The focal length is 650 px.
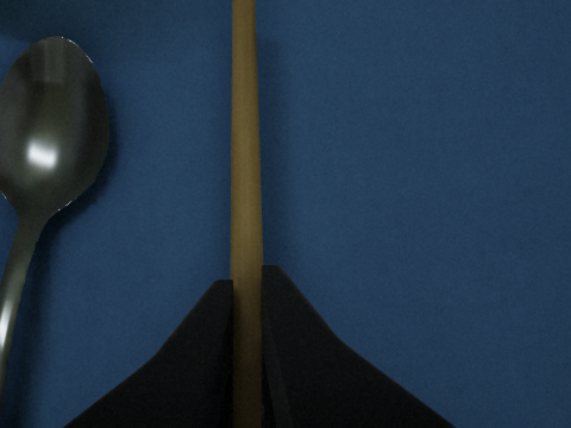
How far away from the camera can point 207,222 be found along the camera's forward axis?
5.78 inches

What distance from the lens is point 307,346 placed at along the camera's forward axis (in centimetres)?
6.9

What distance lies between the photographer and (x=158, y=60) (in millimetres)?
155

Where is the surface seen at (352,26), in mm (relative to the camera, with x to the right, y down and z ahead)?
(16, -46, 159)

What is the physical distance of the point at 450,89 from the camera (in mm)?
157

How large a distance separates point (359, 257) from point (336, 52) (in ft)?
0.165

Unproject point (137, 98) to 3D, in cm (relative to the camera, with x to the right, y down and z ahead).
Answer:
(-3.5, -2.8, 15.3)

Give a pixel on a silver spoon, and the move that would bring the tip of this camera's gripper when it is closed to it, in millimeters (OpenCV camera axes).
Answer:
(60, 139), offset (-46, -32, 39)

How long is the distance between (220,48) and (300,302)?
0.299 feet

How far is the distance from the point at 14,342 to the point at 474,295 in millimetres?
102

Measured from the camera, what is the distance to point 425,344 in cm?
14.3

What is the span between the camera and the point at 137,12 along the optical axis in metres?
0.158

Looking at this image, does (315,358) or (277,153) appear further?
(277,153)

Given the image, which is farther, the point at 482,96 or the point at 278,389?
the point at 482,96

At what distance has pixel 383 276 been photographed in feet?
0.479

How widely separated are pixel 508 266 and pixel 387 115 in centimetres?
4.4

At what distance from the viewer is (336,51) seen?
158 mm
